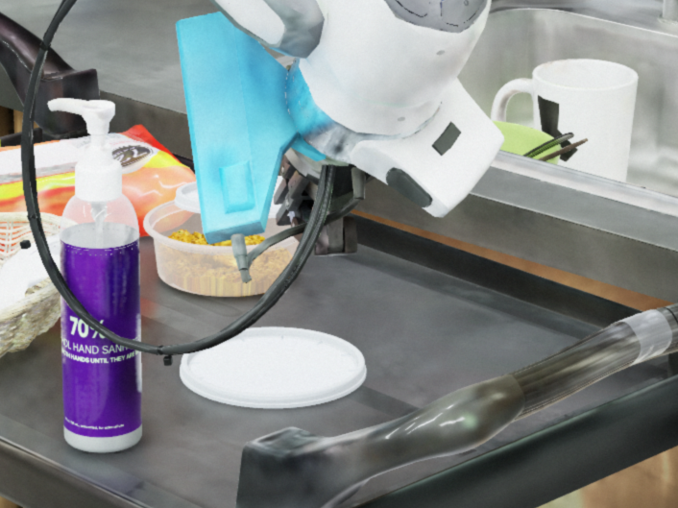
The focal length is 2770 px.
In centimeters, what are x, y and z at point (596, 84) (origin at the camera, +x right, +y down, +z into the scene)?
(22.6, -14.8, 242.4)

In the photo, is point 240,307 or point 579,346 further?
point 240,307

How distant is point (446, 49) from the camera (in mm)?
1489

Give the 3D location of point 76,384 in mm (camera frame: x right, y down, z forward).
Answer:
(-156, 77, 1638)

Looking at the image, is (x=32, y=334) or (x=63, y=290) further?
(x=32, y=334)

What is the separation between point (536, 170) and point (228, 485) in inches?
20.34

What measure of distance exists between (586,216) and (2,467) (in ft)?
1.65

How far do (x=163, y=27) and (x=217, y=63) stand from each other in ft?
2.60

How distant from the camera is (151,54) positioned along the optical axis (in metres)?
2.33

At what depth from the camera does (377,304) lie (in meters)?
1.89

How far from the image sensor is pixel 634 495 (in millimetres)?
2009

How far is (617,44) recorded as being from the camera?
8.025 ft

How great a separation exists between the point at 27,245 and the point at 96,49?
2.482 ft

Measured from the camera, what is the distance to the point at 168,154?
203.1cm

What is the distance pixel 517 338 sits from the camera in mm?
1835

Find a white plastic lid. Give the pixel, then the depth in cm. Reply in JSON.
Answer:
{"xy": [259, 370], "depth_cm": 176.7}

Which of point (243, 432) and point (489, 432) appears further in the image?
point (243, 432)

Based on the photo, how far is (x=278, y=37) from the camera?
5.031 feet
